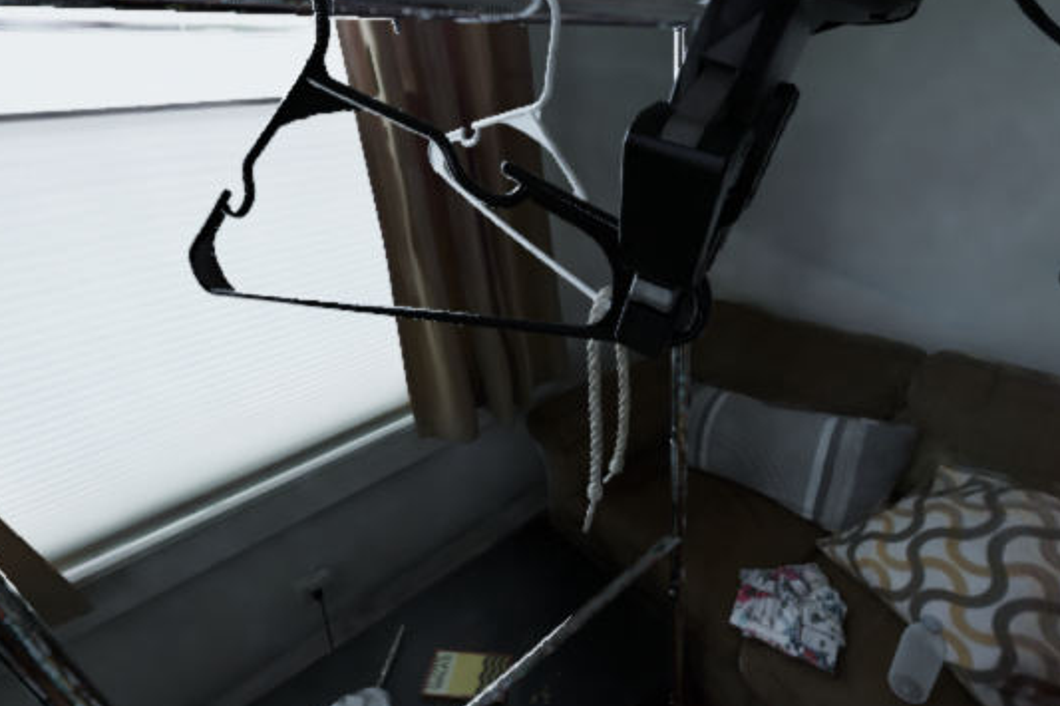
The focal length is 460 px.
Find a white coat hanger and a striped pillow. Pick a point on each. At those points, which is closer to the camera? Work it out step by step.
White coat hanger: at (533, 126), depth ≈ 45.4 cm
Striped pillow: at (798, 448), depth ≈ 131.8 cm
Compare the depths: 45.4 < 131.8
Closer to the camera: white coat hanger
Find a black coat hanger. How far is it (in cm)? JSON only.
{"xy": [337, 98], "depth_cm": 23.7}
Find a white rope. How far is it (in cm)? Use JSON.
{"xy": [595, 488], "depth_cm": 51.1}
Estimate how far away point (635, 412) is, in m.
1.597
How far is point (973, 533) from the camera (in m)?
0.969
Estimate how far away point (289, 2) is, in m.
0.292
